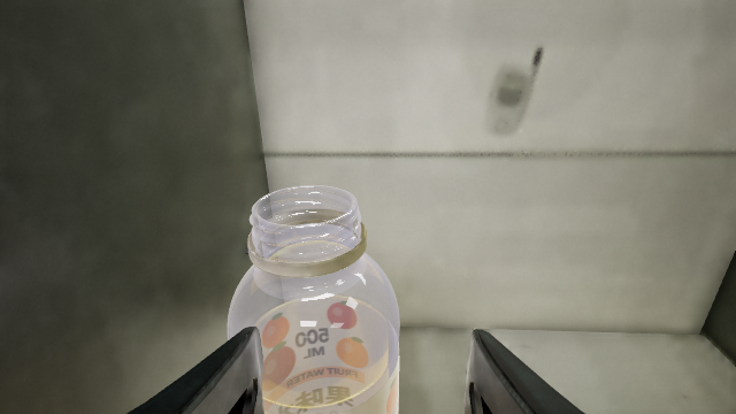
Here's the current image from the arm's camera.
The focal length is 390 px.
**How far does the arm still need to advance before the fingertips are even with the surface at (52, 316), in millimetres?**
13 millimetres.

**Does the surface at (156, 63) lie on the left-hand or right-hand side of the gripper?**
Left.

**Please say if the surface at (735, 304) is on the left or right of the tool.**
Right.

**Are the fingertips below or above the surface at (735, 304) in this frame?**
Below.

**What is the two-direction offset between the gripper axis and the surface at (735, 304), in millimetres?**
289 millimetres to the right and 122 millimetres down.

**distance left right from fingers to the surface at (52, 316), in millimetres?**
89 millimetres to the left.

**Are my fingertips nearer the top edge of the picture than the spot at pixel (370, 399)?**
Yes.

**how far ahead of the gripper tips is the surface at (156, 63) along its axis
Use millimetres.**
94 millimetres.

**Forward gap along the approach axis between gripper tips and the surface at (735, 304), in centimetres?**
17.1 centimetres.

